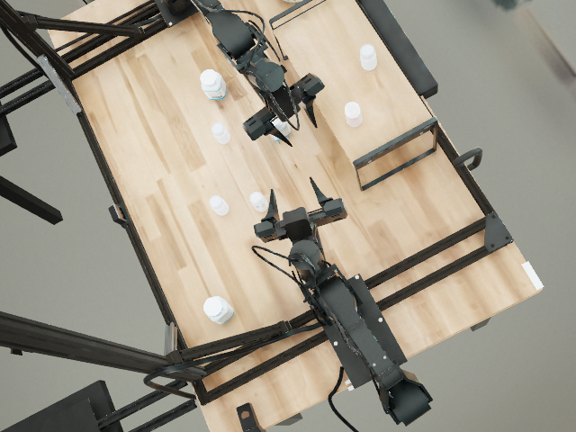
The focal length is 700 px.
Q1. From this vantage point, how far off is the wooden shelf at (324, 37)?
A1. Approx. 1.59 m.

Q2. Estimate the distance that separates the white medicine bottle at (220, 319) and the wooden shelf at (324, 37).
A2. Approx. 0.67 m.

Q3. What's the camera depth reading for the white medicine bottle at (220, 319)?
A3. Approx. 1.54 m.

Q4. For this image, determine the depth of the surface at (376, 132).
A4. Approx. 1.50 m.

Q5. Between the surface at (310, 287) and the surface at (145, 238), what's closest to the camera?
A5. The surface at (310, 287).

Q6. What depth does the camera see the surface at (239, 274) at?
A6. Approx. 1.62 m.

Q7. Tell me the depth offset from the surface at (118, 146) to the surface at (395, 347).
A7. Approx. -0.29 m.

